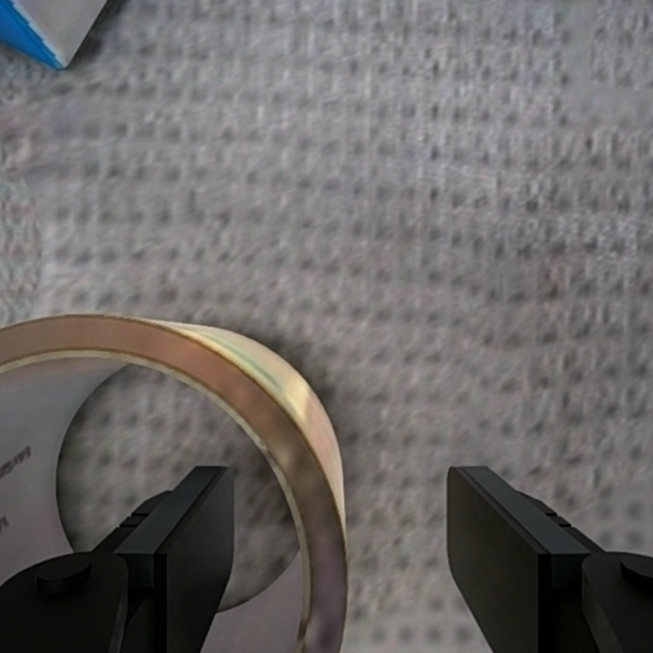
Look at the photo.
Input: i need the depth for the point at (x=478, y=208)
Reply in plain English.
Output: Seen from the camera, the point at (x=478, y=208) lies at a depth of 12.4 centimeters.
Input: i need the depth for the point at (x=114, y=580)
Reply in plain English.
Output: Seen from the camera, the point at (x=114, y=580) lies at a depth of 4.6 centimeters.
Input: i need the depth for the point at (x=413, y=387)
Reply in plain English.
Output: Seen from the camera, the point at (x=413, y=387) lies at a depth of 12.4 centimeters.
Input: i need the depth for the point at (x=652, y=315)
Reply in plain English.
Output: Seen from the camera, the point at (x=652, y=315) lies at a depth of 12.4 centimeters.
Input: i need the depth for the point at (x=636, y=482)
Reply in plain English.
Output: Seen from the camera, the point at (x=636, y=482) lies at a depth of 12.4 centimeters.
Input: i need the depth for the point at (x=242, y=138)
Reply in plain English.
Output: Seen from the camera, the point at (x=242, y=138) lies at a depth of 12.3 centimeters.
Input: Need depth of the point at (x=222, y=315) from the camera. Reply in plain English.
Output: The point at (x=222, y=315) appears at a camera distance of 12.3 centimeters.
